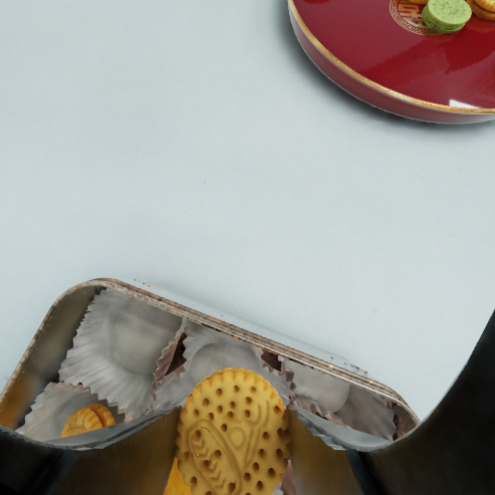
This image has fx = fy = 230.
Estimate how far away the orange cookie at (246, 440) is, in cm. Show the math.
Physical size ≈ 4.6 cm
Edges: (174, 440), (289, 440)
Size in pixels = 289 − 174 = 115 px
Distance from the camera = focal length × physical size / size in pixels = 230 × 4.6 / 115 = 9.2 cm
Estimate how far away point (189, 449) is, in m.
0.093
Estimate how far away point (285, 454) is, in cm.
9.2
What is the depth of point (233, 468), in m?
0.091
